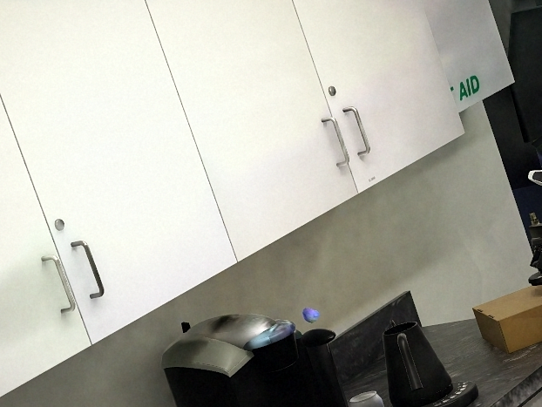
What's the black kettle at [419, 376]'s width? 0.11 meters.
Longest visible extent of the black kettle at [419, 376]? 0.18 meters.
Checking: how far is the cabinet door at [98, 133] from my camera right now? 3.67 meters.
